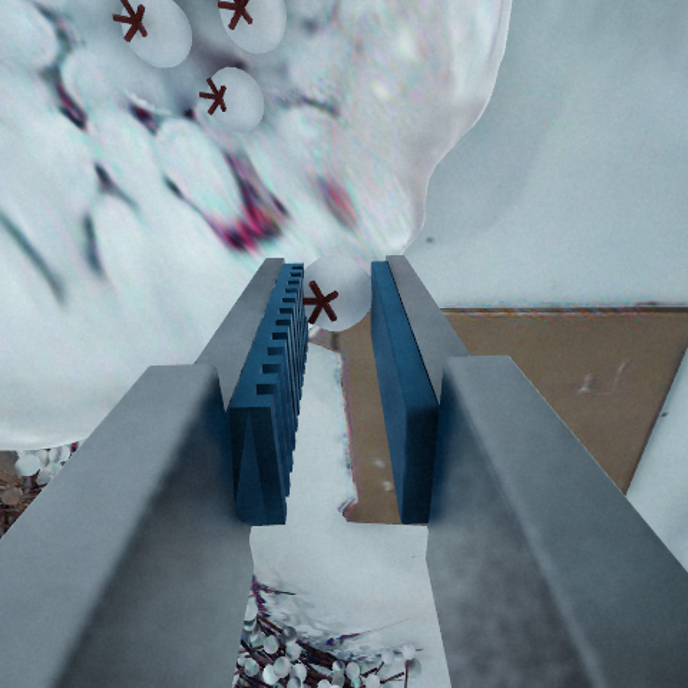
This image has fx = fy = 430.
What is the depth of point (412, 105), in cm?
10.2
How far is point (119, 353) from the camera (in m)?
0.09
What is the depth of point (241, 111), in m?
0.11
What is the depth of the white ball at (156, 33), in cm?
9.3
